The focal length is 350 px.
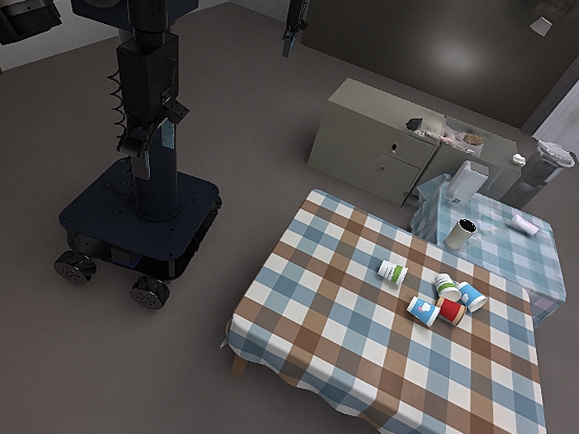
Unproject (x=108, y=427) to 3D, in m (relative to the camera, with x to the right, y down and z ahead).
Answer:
(-0.579, 0.673, 1.105)

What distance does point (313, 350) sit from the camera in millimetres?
966

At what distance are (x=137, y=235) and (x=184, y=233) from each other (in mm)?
168

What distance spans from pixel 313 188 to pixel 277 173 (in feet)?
0.801

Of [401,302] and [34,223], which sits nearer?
[401,302]

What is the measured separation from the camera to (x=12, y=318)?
1.264 meters

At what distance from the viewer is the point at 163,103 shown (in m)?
0.508

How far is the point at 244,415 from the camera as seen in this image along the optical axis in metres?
1.212

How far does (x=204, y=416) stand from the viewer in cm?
118.2

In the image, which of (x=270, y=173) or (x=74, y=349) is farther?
(x=270, y=173)

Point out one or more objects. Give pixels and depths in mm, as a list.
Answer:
- white rounded box (477,175): 1621 mm
- white green paper cup (395,273): 1157 mm
- beige tumbler (465,232): 1414 mm
- blue white paper cup (471,299): 1156 mm

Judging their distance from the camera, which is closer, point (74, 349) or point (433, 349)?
point (433, 349)

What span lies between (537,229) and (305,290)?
129.7cm

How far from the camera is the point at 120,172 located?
1520 millimetres

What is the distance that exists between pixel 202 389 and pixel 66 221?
0.796 metres

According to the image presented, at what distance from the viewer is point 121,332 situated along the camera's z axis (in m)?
1.313

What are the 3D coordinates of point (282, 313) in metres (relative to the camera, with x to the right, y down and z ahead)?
(-0.021, 0.287, 1.023)

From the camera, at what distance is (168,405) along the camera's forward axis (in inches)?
46.57
